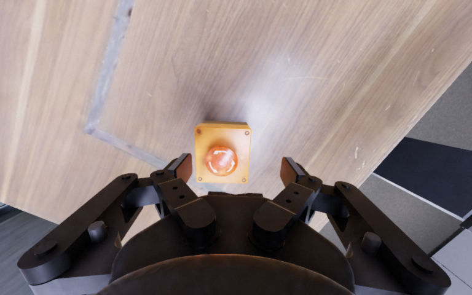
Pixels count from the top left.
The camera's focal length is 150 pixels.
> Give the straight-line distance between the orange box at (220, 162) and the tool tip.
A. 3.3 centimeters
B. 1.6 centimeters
A.
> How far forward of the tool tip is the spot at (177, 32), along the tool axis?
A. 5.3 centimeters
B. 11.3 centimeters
B.
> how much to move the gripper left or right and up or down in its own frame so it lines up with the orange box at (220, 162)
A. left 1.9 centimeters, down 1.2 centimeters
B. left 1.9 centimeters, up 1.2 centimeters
A.
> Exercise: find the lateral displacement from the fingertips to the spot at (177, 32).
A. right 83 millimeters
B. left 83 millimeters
B.
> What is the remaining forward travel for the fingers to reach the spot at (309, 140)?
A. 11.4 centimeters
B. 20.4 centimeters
A.
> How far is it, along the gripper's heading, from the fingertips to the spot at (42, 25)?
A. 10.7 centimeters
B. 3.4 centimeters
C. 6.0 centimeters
A.
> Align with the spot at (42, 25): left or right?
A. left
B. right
A.
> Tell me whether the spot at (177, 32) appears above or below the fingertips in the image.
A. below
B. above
B.
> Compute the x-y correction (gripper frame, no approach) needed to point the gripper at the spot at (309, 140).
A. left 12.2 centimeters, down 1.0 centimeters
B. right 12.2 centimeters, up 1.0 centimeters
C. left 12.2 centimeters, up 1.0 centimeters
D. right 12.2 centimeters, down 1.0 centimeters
D.
